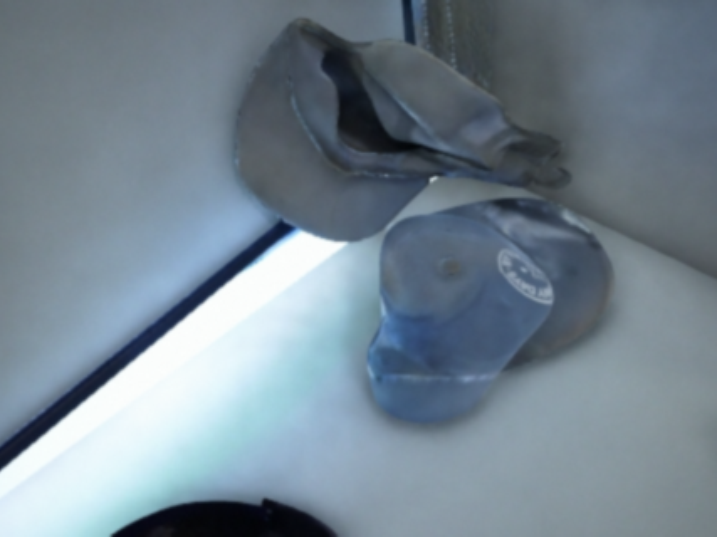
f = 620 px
From where the picture was taken, the grey hat at 375,126 is about 21.0 inches away.
From where the picture was taken, the light blue cap at 459,331 is about 16.7 inches away.
From where the picture was taken, the surface at 68,165 is about 15.1 inches away.
From where the picture was taken, the surface at 44,20 is about 13.4 inches away.
From where the picture was taken, the surface at 516,156 is about 21.4 inches away.
From where the picture was taken, the surface at 14,218 is about 14.6 inches away.
Measured from the camera, the surface at 88,64 is 14.6 inches away.
In camera coordinates, the surface at 123,207 has a depth of 16.9 inches.
